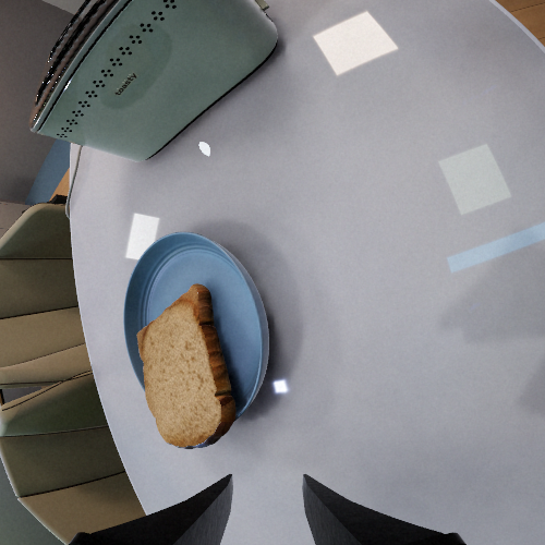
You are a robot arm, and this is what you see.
[request] If I'm looking through this camera, how far away is the pale green toaster at (140, 15) in inches? Round it.
[reply] 7
[request] Estimate the camera's range to the surface at (383, 392). Answer in inches. Round it.
[reply] 8
[request] Which one is more distant from the lens: the surface at (440, 159) or the surface at (291, 278)?
[reply] surface at (291, 278)
[request] Looking at this photo, what's the depth of the brown bread slice at (183, 383) in inches? Round it.
[reply] 10
[request] How far away does the surface at (259, 183) sit from the point where this was shot in inches? Round it.
[reply] 11
[request] What depth does the camera see the surface at (494, 483) at in inches? Round it.
[reply] 6
[request] What's farther from the viewpoint: the surface at (378, 112) or the surface at (487, 292)?
[reply] surface at (378, 112)
